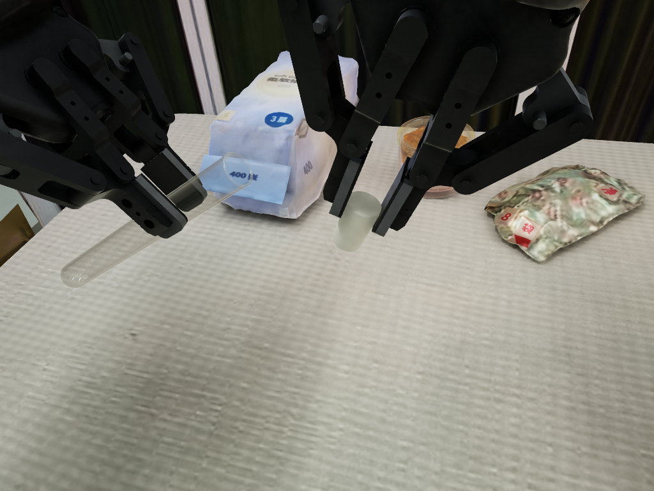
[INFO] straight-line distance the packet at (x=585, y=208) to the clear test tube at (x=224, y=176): 15.1 in.
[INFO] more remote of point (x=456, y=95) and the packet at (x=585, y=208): The packet at (x=585, y=208).
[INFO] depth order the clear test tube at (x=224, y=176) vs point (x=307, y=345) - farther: Point (x=307, y=345).
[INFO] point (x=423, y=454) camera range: 13.0 in.
